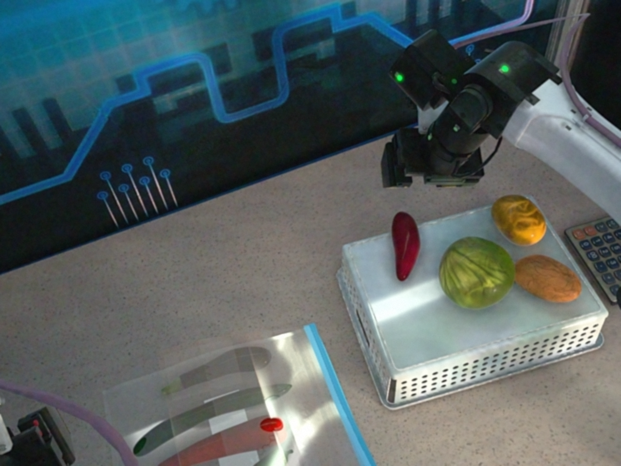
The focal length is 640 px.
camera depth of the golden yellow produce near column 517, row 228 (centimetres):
90
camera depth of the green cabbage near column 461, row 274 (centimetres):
83
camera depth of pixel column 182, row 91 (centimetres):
99
